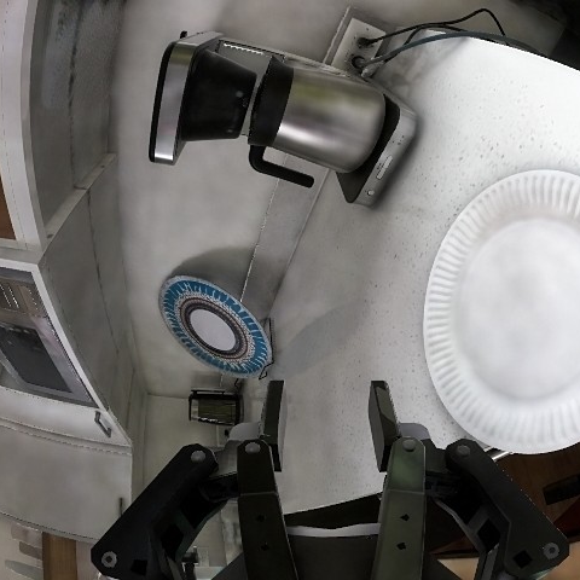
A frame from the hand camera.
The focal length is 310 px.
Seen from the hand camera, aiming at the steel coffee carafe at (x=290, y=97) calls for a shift up.
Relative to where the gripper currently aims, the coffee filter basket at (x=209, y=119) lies 15.2 cm left and 17.5 cm up.
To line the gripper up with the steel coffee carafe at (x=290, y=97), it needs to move 4.7 cm left.
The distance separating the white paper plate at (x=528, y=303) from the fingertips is 18.0 cm.
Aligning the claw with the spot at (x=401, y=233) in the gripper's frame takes 9.9 cm right and 1.8 cm up.
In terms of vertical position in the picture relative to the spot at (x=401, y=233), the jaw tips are further down.
